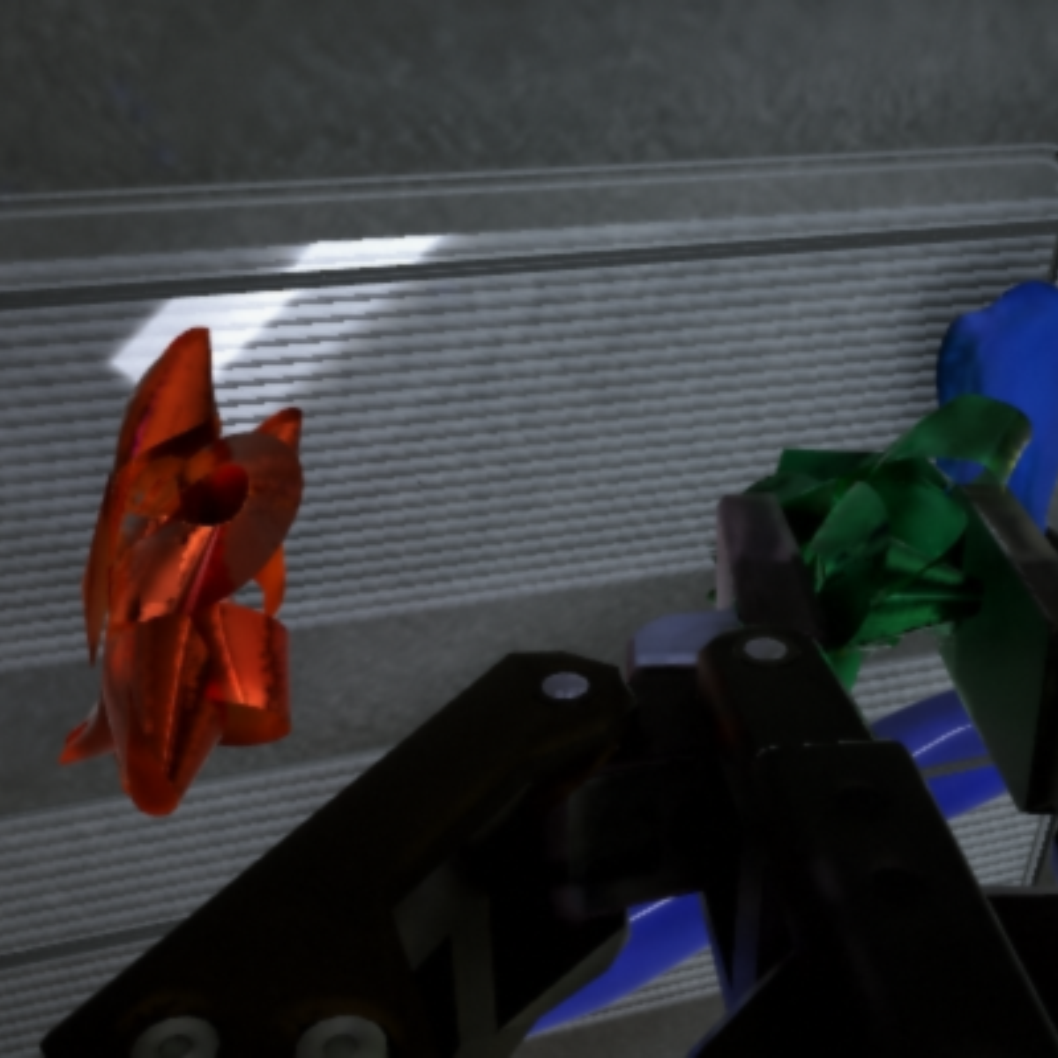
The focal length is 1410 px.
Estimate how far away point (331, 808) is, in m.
0.104
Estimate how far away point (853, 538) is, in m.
0.146
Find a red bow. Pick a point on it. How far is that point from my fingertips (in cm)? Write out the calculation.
Where the fingertips would meet: at (860, 567), depth ≈ 17.2 cm
Red bow: at (234, 511), depth ≈ 18.1 cm
Ahead = object depth - fingertip depth = 18.1 - 17.2 = 0.9 cm
Right of the fingertips ≈ -7.9 cm
Down from the fingertips ≈ -0.7 cm
Straight-line distance = √(ahead² + right² + down²) = √(0.9² + (-7.9)² + (-0.7)²) = 8.0 cm
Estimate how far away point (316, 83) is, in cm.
21.0
